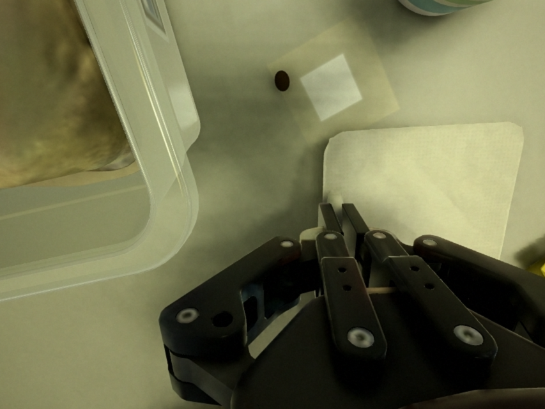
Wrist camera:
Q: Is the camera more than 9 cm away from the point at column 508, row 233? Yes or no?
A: Yes.
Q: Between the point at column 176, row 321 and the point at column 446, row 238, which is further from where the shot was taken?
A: It's the point at column 446, row 238.
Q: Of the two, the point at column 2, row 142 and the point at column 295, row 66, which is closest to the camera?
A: The nearer one is the point at column 2, row 142.
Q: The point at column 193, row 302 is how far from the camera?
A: It's 8.8 cm away.
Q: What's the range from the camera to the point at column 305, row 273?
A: 12.2 cm, roughly.
